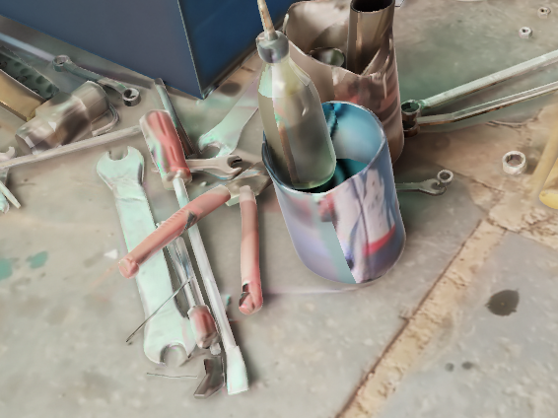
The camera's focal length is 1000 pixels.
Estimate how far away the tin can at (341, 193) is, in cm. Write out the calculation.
Real size ≈ 9.3 cm
Opposite edges: (283, 215), (393, 175)
Apparent size = √((393 - 283)² + (215 - 175)²) = 117 px
Distance from the camera = focal length · real size / apparent size = 1000 · 9.3 / 117 = 79.5 cm
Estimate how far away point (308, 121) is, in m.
0.777
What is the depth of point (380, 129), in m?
0.792
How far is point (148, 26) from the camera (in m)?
1.011
